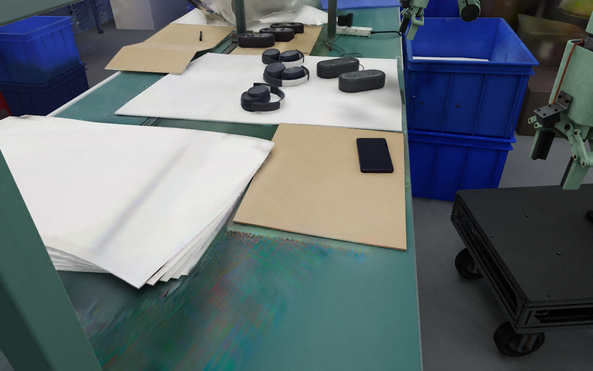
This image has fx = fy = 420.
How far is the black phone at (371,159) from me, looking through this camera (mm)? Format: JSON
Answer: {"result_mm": 1054}
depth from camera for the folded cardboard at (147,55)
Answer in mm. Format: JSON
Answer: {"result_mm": 1754}
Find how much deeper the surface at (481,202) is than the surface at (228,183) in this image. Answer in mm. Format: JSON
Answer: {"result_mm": 533}
